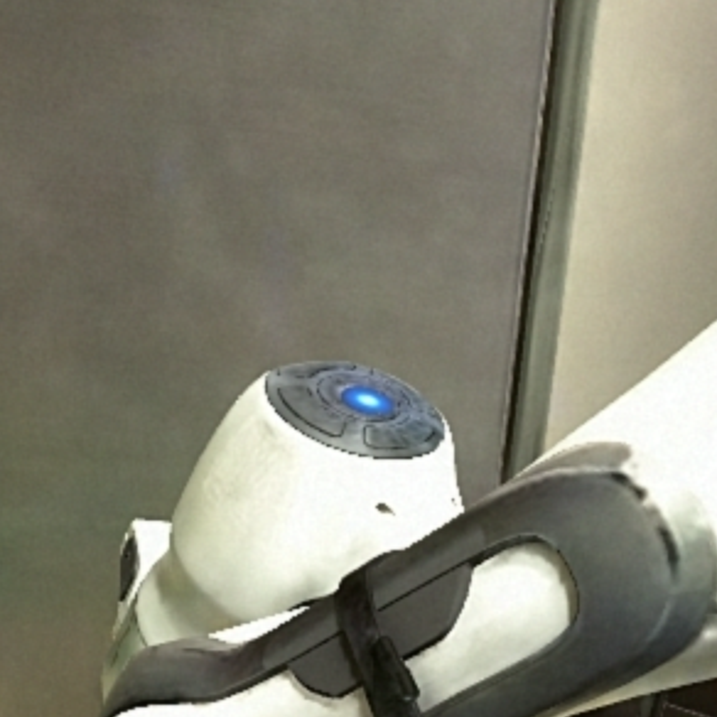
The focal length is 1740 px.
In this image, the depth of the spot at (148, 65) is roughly 800 mm.
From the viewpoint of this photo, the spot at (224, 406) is 847 mm away.
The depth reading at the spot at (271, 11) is 760 mm.
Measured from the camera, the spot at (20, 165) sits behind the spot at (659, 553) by 418 mm.
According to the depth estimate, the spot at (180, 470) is 874 mm from the camera.
